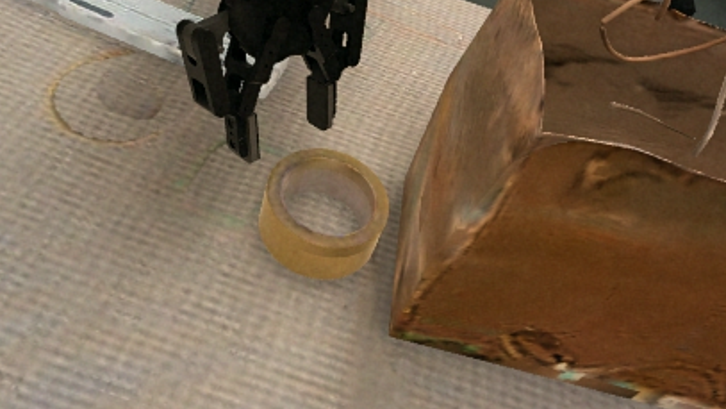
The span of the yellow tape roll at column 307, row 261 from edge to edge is ten centimetres.
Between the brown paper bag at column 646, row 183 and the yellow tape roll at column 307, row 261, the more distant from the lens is the yellow tape roll.
